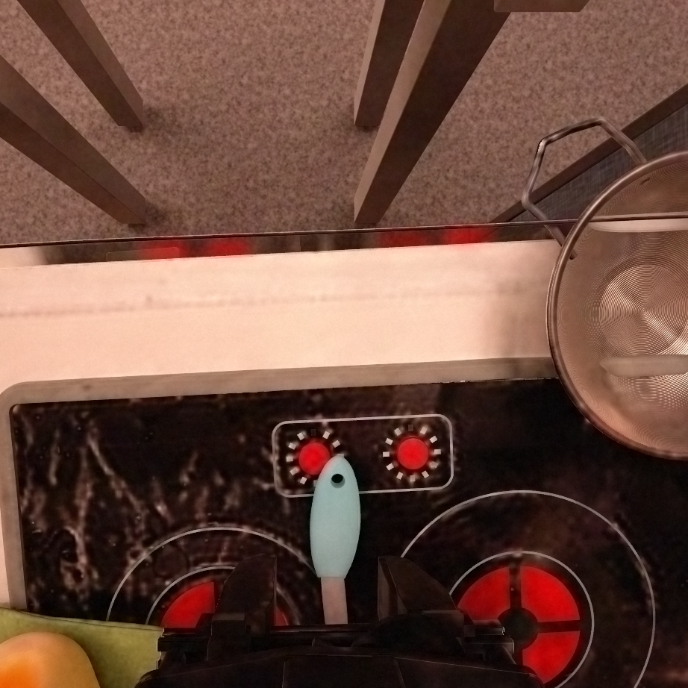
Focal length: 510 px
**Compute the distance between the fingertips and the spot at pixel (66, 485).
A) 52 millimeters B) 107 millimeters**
B)

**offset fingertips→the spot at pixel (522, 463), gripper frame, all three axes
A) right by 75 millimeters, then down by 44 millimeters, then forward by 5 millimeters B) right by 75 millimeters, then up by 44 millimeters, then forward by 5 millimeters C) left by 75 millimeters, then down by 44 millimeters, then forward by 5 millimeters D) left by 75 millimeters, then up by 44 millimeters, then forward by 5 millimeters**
B)

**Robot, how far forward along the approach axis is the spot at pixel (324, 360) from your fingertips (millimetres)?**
8 millimeters

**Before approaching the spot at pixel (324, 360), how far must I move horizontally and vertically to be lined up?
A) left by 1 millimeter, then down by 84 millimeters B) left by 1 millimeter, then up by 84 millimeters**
B)

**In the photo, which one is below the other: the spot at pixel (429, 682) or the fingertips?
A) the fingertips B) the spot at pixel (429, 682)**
B)

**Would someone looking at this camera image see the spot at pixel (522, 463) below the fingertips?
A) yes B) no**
B)

